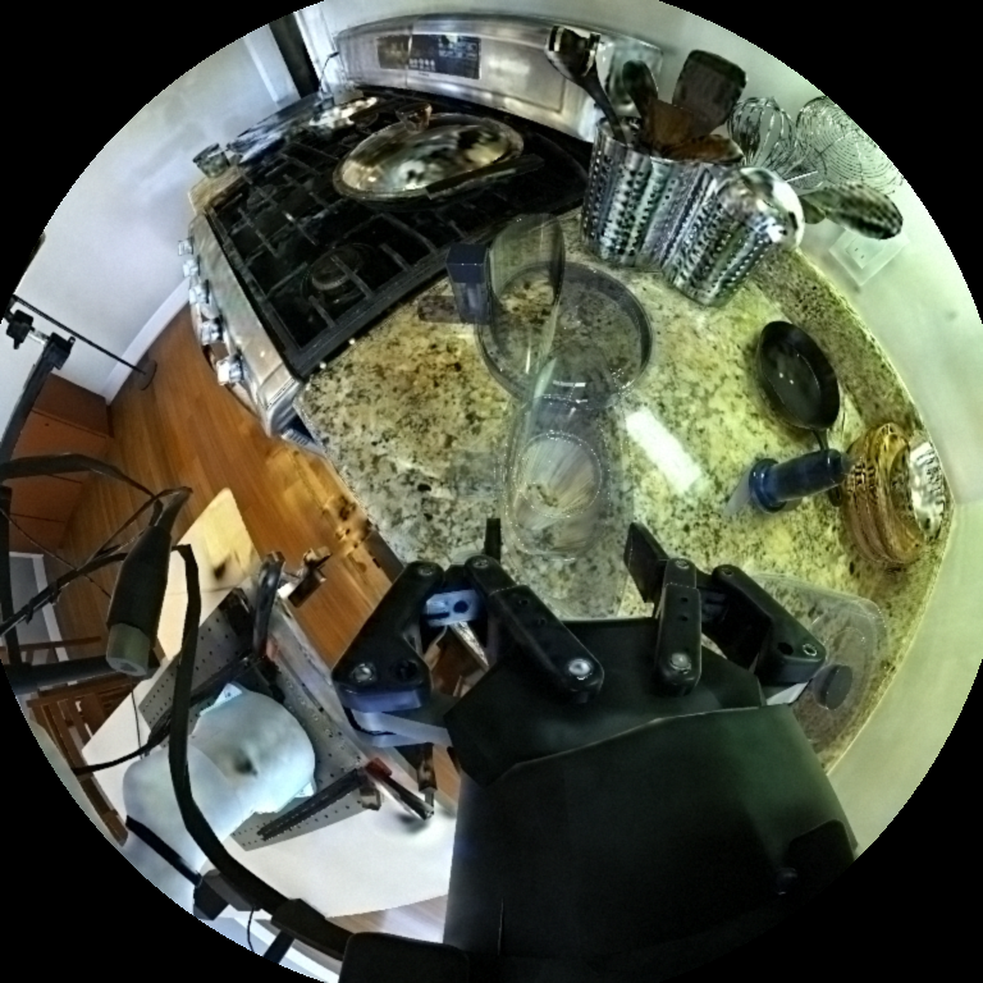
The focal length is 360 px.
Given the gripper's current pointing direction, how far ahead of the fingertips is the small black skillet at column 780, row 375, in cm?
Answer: 24.2 centimetres
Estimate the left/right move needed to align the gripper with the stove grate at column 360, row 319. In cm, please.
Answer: left 20.0 centimetres
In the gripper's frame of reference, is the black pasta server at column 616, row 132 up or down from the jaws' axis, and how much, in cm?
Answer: up 37.4 centimetres
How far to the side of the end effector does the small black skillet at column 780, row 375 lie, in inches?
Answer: right 13.4 inches
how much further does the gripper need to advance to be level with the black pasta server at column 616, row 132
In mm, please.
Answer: 215 millimetres
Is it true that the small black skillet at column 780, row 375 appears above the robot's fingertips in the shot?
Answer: yes
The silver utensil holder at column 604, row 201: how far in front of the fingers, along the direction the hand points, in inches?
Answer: 9.7 inches
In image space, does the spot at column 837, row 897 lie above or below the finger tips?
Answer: below
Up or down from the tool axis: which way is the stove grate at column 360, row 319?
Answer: up
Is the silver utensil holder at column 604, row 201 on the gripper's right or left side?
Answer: right
